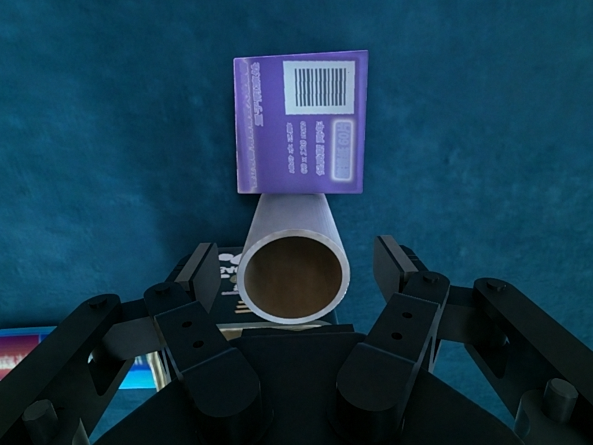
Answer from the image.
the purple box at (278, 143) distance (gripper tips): 5.7 cm
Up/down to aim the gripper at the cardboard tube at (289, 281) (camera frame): down
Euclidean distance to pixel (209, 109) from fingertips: 11.1 cm
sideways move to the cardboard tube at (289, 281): left: 0.3 cm
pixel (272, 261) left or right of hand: left
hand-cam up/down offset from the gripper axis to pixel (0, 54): up: 9.5 cm
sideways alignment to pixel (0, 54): left: 17.1 cm
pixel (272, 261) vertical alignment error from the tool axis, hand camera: down: 1.6 cm
